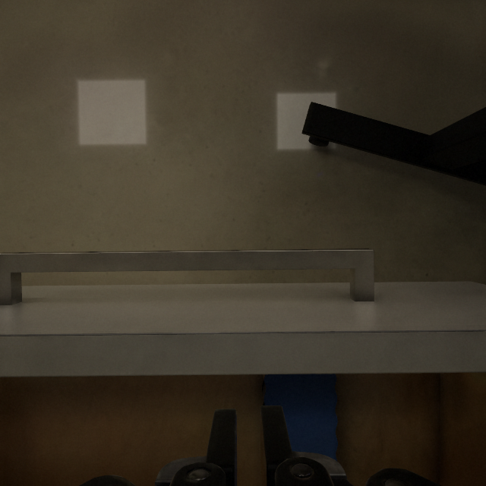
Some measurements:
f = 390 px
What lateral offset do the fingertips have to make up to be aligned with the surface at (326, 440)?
Roughly 2.3 inches right.
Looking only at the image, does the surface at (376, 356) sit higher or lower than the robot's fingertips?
The surface at (376, 356) is higher in the image.
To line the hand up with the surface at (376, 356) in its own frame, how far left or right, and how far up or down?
The sideways and vertical offset from the gripper's axis to the surface at (376, 356) is 2.2 inches right and 0.6 inches up.
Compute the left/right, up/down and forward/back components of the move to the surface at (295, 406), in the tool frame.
It's 1.4 inches right, 1.9 inches down and 5.9 inches forward in the gripper's frame.
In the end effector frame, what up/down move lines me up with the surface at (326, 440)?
Roughly 2.8 inches down.
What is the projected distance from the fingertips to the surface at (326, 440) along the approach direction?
5.9 inches from the fingertips.
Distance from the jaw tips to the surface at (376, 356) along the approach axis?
Around 1.7 inches to go.
